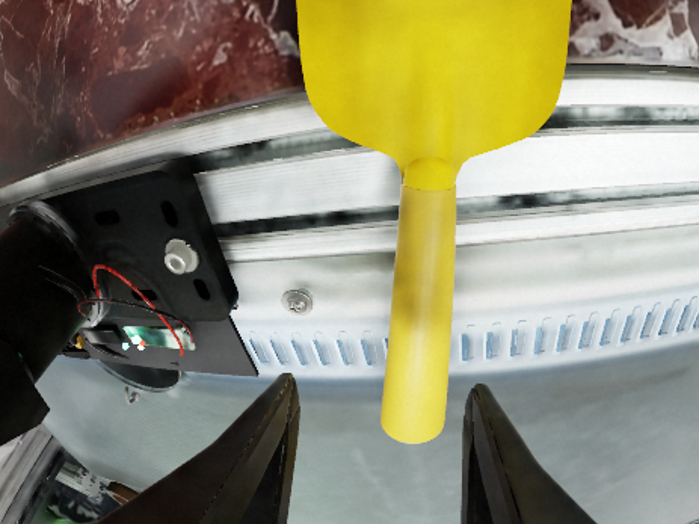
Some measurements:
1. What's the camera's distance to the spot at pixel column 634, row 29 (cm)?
Its depth is about 8.5 centimetres.
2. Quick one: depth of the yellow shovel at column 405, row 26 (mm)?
It's roughly 94 millimetres from the lens.
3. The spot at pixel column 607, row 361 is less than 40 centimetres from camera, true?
Yes
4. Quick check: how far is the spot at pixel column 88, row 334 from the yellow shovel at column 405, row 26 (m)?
0.229 metres or so.
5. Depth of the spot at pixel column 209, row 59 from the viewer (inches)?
Its depth is about 4.5 inches.
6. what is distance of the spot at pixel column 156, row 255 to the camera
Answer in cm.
Its depth is about 15.0 centimetres.
